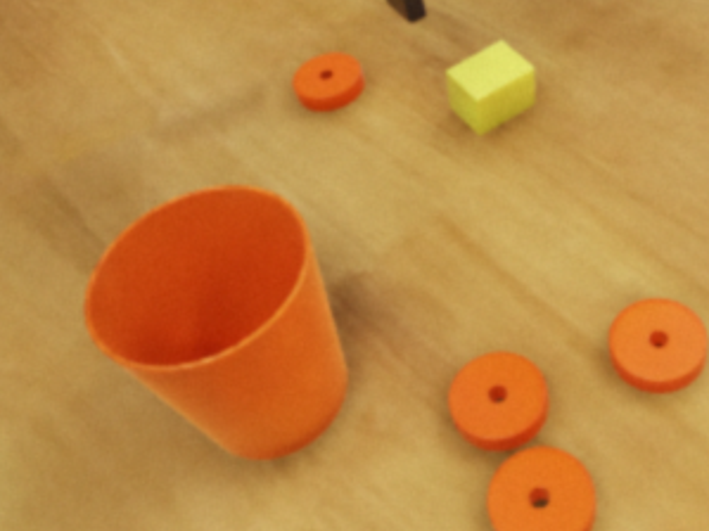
Tell me the distance between the yellow toy block @ [492, 98] and point [520, 186]. About 1.8 in.
Tell me the distance between the orange cup @ [181, 295] and point [449, 295]. About 4.2 in.
Tell me the distance between point [345, 257] and point [667, 278]. About 5.6 in.
Tell me the distance between point [617, 143] and point [437, 69]. About 4.5 in.
camera to point [437, 69] distance pls Looks like 18.6 in.
What depth would a depth sensor at the camera report for point [617, 143]? Somewhere near 16.0 in.
Give me the depth of the yellow toy block @ [492, 98]. It's about 16.3 in away.
How far away does point [667, 278] sit from the point where this was shot? I'd estimate 13.9 in.
